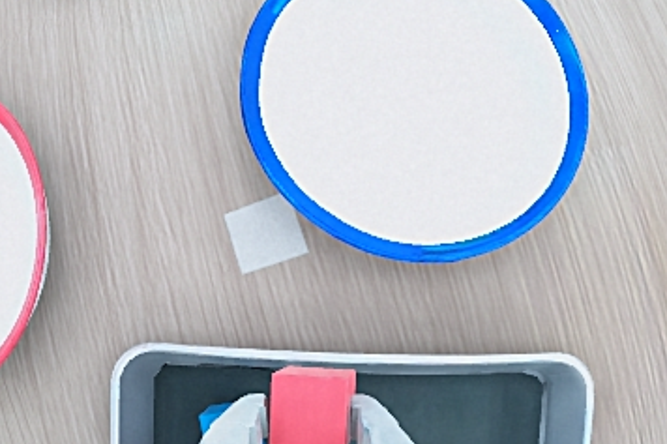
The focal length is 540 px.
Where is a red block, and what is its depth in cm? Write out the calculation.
Location: (317, 422)
Endpoints: (269, 406), (350, 411)
Size in pixels = √((350 − 269)² + (411 − 406)²) = 81 px
Physical size ≈ 2.1 cm
Depth = focal length × physical size / size in pixels = 540 × 2.1 / 81 = 14.0 cm
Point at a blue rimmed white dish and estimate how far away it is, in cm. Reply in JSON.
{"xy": [469, 88], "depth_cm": 23.3}
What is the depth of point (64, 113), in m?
0.238
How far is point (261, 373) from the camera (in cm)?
21.6
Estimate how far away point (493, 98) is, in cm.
23.0
